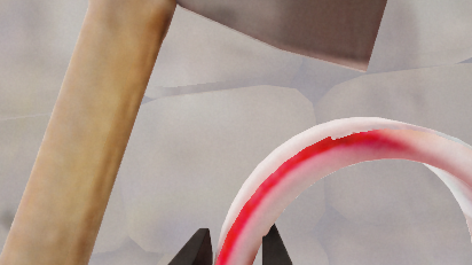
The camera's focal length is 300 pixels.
From the hand's current position, the cleaver knife at [329, 16] is to the right.
Only counting the approach direction, the cleaver knife at [329, 16] is forward of the fingertip plane by 70mm.
